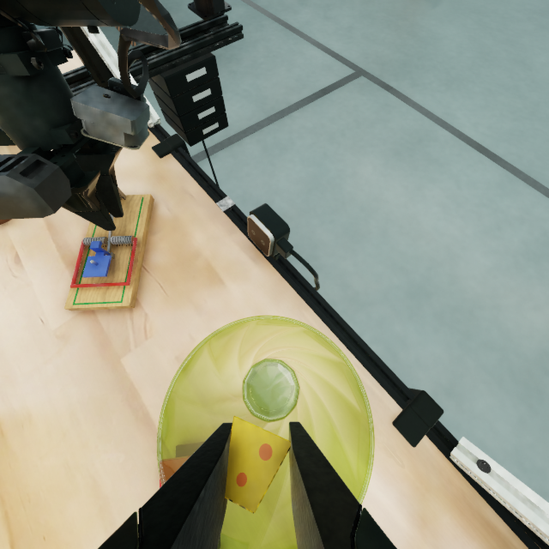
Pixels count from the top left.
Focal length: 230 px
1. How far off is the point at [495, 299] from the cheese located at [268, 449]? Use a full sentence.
The distance separating the cheese located at [268, 449] and the point at [495, 299] is roughly 152.9 cm.
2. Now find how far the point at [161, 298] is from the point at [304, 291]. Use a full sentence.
The real-world distance between the point at [304, 291] and the point at [161, 298] is approximately 17.4 cm.
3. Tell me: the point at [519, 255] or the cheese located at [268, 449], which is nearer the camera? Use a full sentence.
Of the point at [519, 255] and the cheese located at [268, 449], the camera is closer to the cheese located at [268, 449].
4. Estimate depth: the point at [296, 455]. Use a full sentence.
The camera is separated from the point at [296, 455] by 6.0 cm.
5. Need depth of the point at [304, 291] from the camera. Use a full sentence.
Seen from the camera, the point at [304, 291] lies at a depth of 28.2 cm.
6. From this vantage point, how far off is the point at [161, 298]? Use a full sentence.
The depth at the point at [161, 298] is 27.5 cm.
